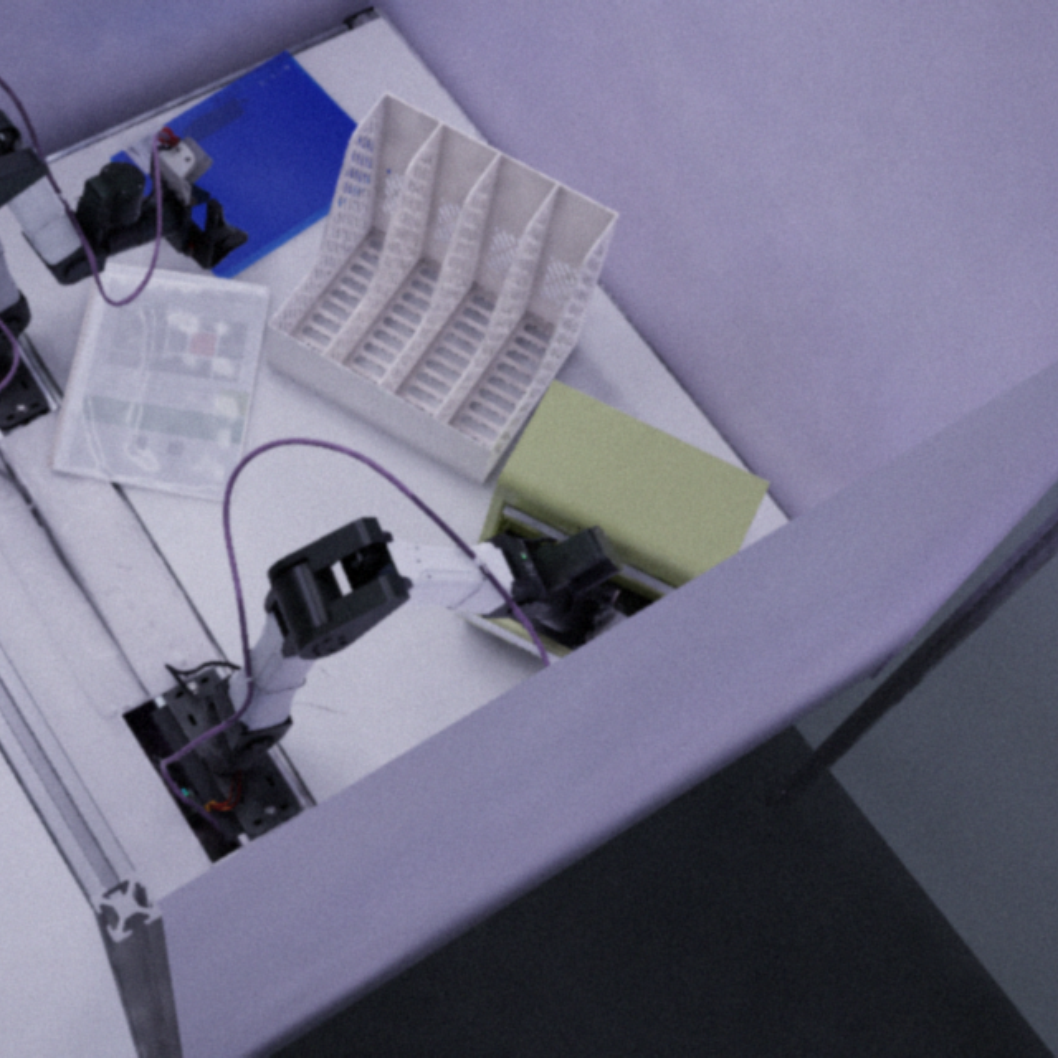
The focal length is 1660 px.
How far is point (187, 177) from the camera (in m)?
2.049
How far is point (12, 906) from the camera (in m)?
1.847
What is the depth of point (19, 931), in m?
1.836
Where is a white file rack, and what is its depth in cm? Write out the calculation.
Position in the image: (457, 181)
Endpoints: (368, 421), (508, 155)
Span in pixels = √((508 − 368)² + (421 − 155)²) = 301 px
Actual span ≈ 37.5 cm
Depth = focal length × actual span ÷ span in pixels = 1660 × 37.5 ÷ 301 = 206.8 cm
